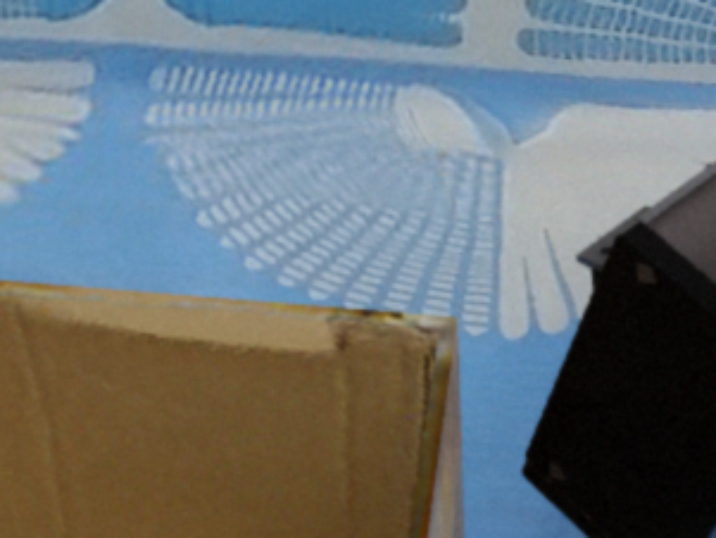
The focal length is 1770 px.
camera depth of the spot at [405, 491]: 0.44 m
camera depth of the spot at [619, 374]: 0.34 m
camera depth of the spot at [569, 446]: 0.37 m
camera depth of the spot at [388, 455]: 0.43 m
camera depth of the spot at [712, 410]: 0.33 m
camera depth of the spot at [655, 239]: 0.32 m
